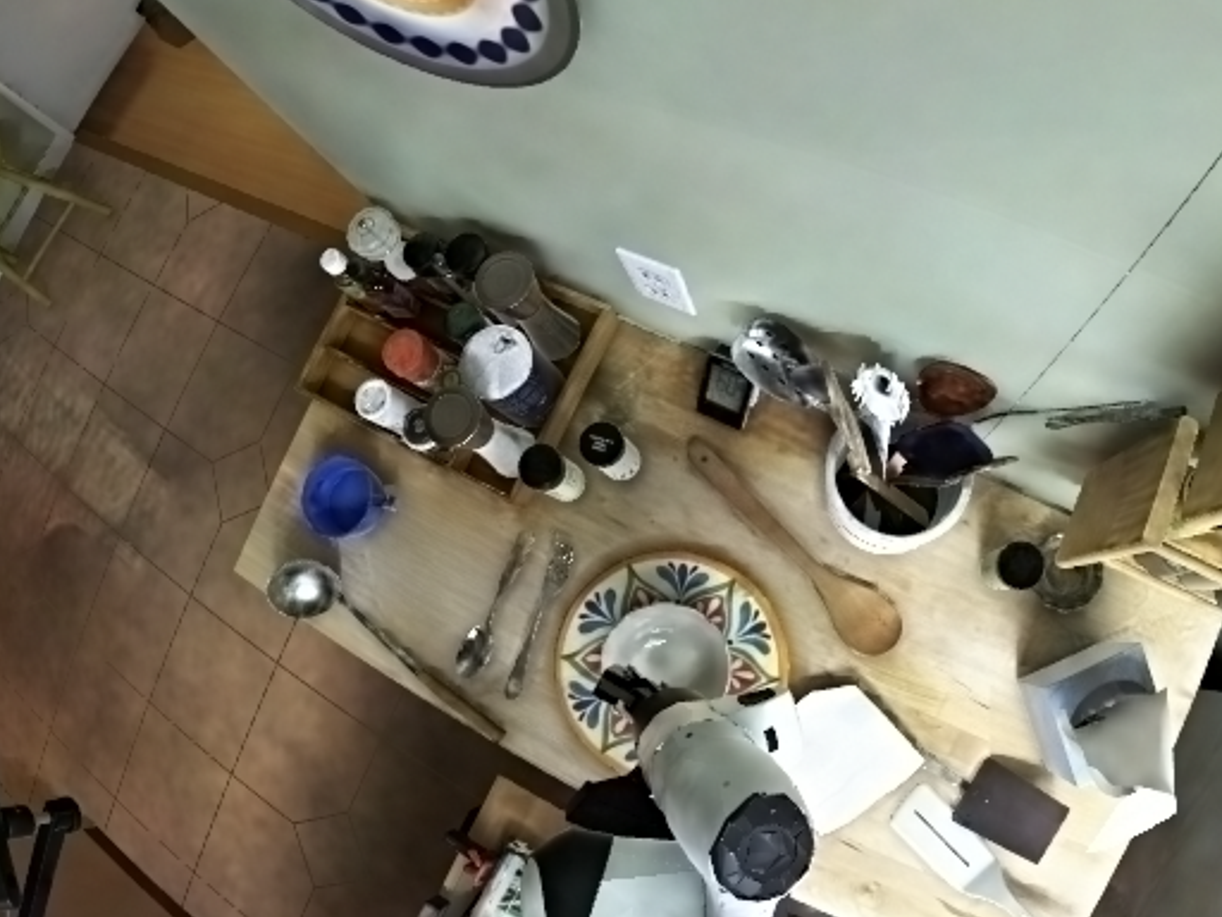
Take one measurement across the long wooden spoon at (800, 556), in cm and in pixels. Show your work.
Physical size ~ 32.7 cm
Edge pixels: (691, 446), (892, 648)
Size in the image = sqrt((892 - 691)**2 + (648 - 446)**2) = 285 px
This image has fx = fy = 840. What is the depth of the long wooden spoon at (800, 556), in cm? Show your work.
Depth = focal length * physical size / size in the image = 840 * 32.7 / 285 = 96.4 cm
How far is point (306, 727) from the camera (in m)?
1.95
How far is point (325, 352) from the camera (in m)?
1.08
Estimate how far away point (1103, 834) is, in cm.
55.2
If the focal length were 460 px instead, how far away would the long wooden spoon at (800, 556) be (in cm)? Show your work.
Depth = focal length * physical size / size in the image = 460 * 32.7 / 285 = 52.8 cm
